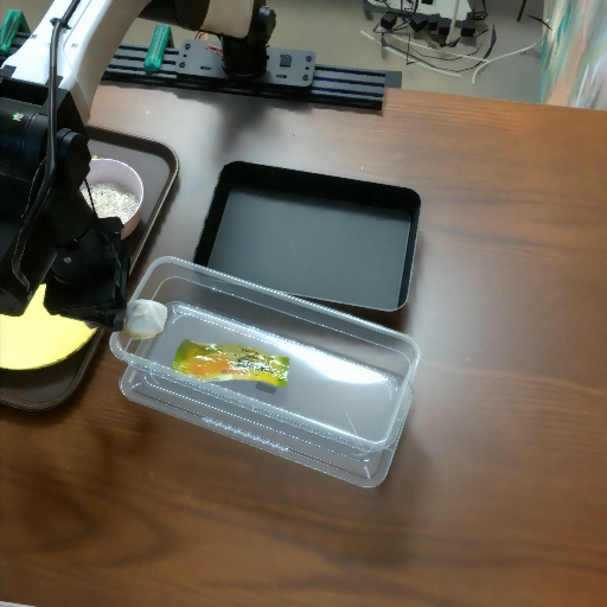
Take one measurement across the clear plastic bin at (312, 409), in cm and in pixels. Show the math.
Physical size ≈ 15.0 cm
Edge pixels: (241, 420), (286, 294)
Size in the image = sqrt((286 - 241)^2 + (420 - 294)^2) = 134 px
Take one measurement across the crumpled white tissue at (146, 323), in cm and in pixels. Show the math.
Physical size ≈ 4.0 cm
Edge pixels: (146, 300), (146, 338)
Size in the image = 338 - 300 = 38 px
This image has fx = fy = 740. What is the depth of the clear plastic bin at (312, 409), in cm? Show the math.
Depth = focal length * physical size / size in the image = 740 * 15.0 / 134 = 82.8 cm
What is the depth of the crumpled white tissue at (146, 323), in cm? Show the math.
Depth = focal length * physical size / size in the image = 740 * 4.0 / 38 = 77.9 cm
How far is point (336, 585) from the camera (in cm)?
77.5
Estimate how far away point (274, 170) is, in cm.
98.0
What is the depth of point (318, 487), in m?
0.822
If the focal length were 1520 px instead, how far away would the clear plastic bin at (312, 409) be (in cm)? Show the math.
Depth = focal length * physical size / size in the image = 1520 * 15.0 / 134 = 170.1 cm
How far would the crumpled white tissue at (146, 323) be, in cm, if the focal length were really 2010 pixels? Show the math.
Depth = focal length * physical size / size in the image = 2010 * 4.0 / 38 = 211.6 cm
